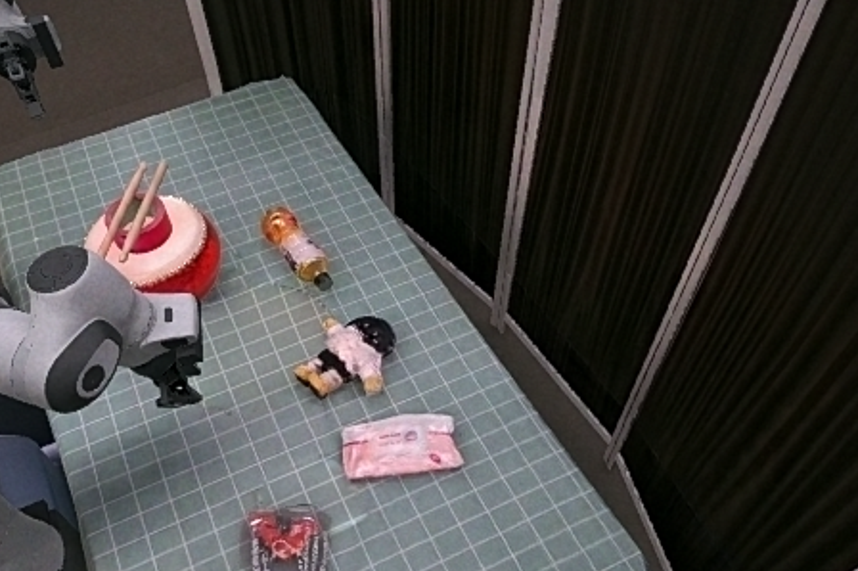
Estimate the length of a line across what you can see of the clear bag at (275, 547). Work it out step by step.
Real span ~ 13.5 cm
Edge pixels: (237, 547), (329, 547)
Span in the image = 329 - 237 = 92 px
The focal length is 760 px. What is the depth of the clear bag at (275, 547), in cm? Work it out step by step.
Depth = focal length * real span / span in the image = 760 * 13.5 / 92 = 111.5 cm
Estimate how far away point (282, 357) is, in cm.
133.4
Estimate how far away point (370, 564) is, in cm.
111.3
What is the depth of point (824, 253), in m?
1.024
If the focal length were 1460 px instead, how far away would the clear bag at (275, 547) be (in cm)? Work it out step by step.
Depth = focal length * real span / span in the image = 1460 * 13.5 / 92 = 214.2 cm
